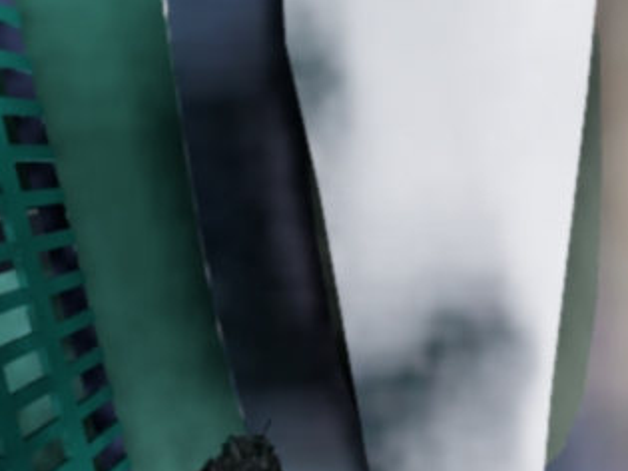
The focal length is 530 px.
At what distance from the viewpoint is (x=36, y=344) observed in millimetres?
185

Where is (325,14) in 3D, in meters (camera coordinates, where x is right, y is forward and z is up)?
(0.004, 0.116, 0.047)

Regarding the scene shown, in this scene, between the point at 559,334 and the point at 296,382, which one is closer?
the point at 559,334

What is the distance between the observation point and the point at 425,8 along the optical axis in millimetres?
108

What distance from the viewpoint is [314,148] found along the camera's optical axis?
0.401 ft

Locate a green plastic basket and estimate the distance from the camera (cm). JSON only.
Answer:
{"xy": [144, 312], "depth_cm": 20.0}

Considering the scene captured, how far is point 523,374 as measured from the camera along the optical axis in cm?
12.4

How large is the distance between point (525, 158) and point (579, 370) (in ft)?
0.189

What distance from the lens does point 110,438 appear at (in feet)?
0.672

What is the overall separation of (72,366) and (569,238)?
0.519ft

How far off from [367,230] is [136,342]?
11.3 cm

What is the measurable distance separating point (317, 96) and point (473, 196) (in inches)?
1.56

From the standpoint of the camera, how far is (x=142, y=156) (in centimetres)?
19.0

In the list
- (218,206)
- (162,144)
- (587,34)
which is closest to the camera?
(587,34)

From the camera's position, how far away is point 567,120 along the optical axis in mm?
104

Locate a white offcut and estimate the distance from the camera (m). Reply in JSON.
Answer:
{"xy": [447, 132], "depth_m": 0.110}

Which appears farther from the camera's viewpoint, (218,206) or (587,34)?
(218,206)

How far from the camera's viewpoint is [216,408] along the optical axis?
20.1 cm

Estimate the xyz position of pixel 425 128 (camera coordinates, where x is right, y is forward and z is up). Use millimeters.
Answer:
(24, 111, 23)
